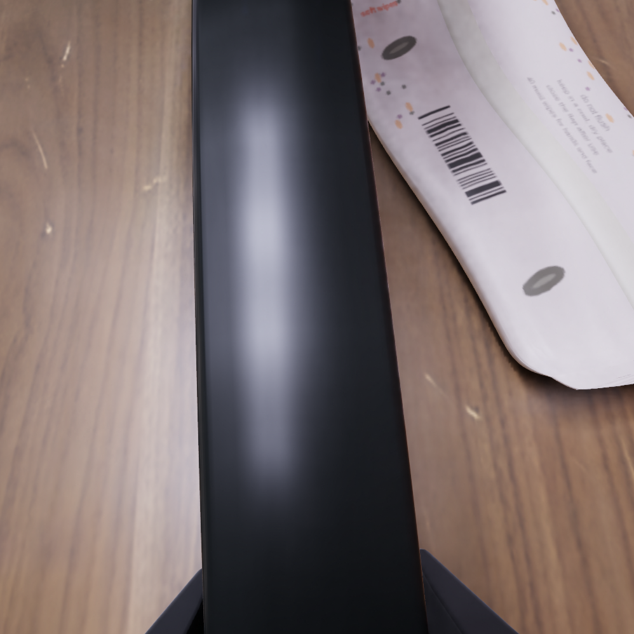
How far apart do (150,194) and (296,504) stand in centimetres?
18.1

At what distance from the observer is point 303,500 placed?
7.3cm

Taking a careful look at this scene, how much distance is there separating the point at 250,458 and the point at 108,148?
0.653ft

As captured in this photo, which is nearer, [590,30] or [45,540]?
[45,540]

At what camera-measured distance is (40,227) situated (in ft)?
0.716

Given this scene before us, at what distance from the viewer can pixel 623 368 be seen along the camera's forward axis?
17.9 cm

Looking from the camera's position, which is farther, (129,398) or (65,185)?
(65,185)

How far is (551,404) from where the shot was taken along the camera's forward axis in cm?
19.3

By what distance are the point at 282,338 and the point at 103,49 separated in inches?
9.20

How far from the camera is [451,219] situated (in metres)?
0.202

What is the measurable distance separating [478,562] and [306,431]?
0.128 metres

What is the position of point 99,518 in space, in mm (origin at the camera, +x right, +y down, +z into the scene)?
(-74, 68, 178)

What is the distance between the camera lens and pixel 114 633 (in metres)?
0.166

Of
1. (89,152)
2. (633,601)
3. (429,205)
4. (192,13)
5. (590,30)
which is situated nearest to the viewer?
(192,13)

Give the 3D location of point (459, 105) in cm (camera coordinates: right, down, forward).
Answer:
(5.5, -8.2, 22.1)

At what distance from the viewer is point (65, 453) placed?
186mm

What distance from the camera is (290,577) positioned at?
0.071 metres
